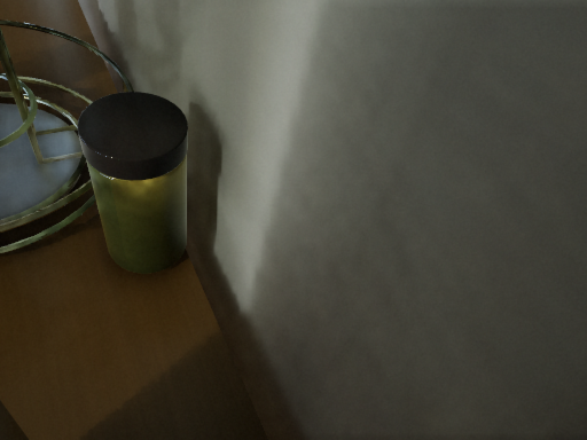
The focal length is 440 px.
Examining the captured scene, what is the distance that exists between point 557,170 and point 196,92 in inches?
7.14

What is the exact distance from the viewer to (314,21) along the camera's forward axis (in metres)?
0.113

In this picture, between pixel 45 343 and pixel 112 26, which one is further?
pixel 112 26

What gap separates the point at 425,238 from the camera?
0.321 feet

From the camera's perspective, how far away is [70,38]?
0.289m

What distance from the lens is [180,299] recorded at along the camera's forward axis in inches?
9.26

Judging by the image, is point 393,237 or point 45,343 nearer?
point 393,237

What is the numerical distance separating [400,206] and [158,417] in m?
0.157

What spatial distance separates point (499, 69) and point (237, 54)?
0.110 meters

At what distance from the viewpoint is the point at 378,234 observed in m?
0.113

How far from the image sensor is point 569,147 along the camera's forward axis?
0.065 m

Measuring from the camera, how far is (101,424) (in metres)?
0.192

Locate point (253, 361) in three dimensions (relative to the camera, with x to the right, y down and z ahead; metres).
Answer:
(-0.023, 0.081, 0.255)

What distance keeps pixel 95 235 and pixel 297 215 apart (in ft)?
0.489

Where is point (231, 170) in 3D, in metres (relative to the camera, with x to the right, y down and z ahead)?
(-0.028, -0.023, 0.202)

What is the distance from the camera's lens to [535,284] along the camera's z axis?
76 mm

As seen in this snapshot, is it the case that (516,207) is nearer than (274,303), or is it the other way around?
(516,207)

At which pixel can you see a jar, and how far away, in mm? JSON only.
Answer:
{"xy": [135, 177], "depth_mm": 180}
